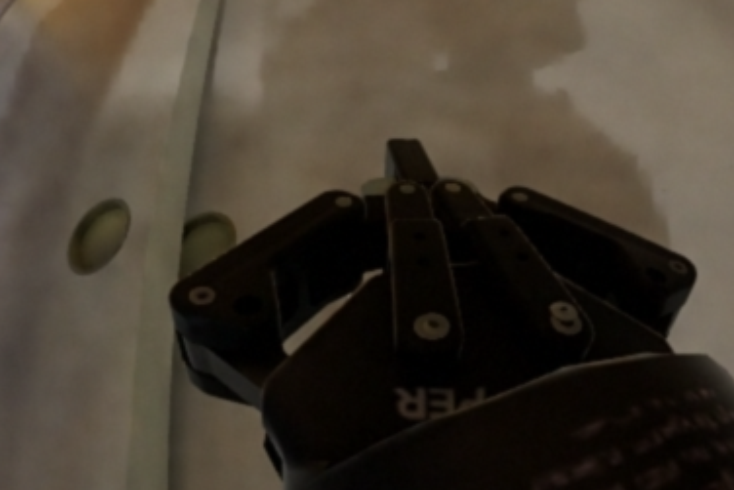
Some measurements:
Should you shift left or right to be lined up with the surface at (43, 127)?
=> left
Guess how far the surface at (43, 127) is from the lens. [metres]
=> 0.439
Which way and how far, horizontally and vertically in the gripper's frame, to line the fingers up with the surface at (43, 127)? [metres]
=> 0.318 to the left, 0.073 down
